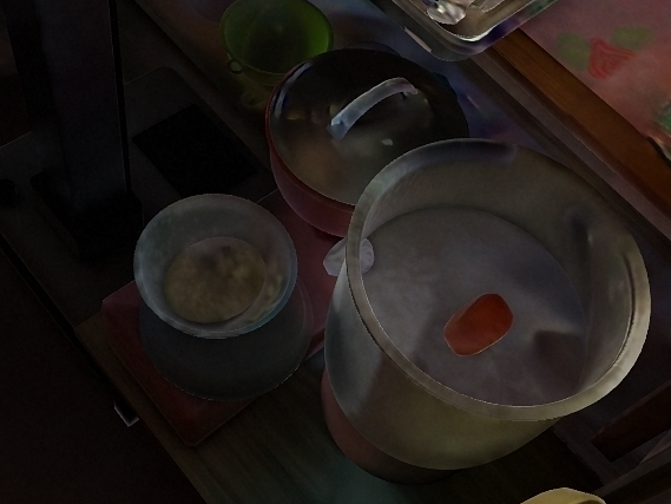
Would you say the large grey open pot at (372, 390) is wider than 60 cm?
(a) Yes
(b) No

(b) No

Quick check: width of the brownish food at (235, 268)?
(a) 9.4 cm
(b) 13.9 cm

(b) 13.9 cm

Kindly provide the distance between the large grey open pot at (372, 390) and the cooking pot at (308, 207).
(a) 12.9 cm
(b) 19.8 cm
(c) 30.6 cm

(c) 30.6 cm

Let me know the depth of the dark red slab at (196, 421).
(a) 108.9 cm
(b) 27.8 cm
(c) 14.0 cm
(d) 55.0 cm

(a) 108.9 cm

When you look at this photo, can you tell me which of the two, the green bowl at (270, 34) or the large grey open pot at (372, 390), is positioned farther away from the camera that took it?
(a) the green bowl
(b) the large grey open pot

(a) the green bowl

